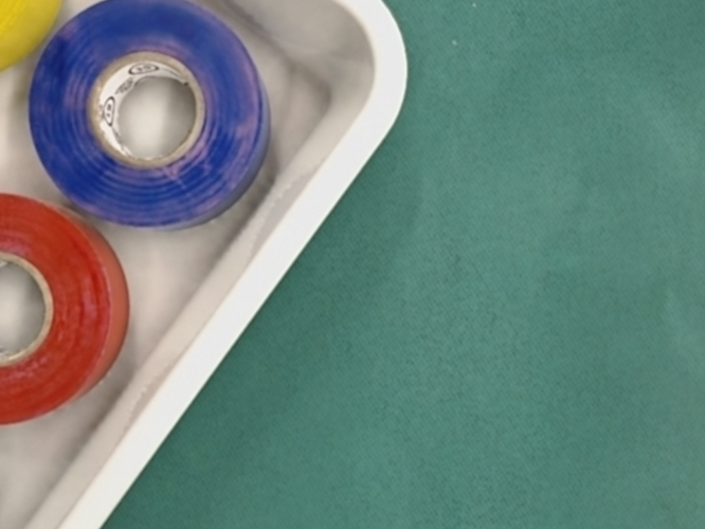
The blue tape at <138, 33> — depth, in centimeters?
25.8cm or so.
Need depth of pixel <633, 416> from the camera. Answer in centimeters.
Roughly 27.0cm.
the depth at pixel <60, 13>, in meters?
Around 0.279m.
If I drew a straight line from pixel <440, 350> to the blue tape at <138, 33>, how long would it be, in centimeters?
Just about 14.4cm.
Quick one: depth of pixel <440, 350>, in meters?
Looks like 0.273m.
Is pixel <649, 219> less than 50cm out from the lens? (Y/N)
Y
